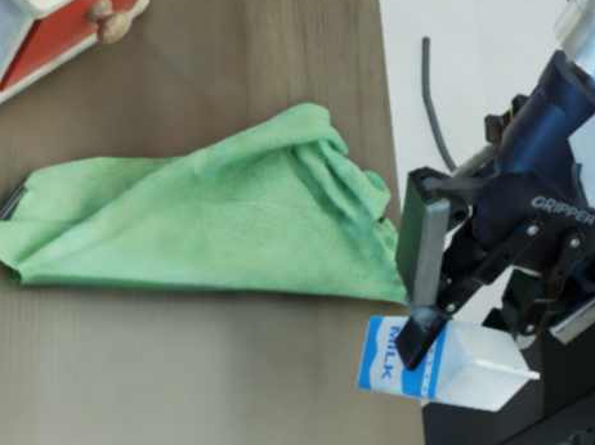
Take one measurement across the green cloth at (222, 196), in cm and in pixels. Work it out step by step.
Physical size ≈ 21.9 cm
Edge pixels: (16, 185), (386, 205)
Size in the image = √((386 − 16)² + (205 − 185)²) = 371 px
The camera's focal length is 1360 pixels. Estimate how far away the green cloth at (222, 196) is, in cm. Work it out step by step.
Distance = focal length × physical size / size in the image = 1360 × 21.9 / 371 = 80.3 cm
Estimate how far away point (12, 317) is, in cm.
72.0
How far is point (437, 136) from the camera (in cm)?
195.1
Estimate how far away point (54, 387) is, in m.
0.712
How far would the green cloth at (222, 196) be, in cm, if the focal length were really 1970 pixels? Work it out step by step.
Distance = focal length × physical size / size in the image = 1970 × 21.9 / 371 = 116.3 cm
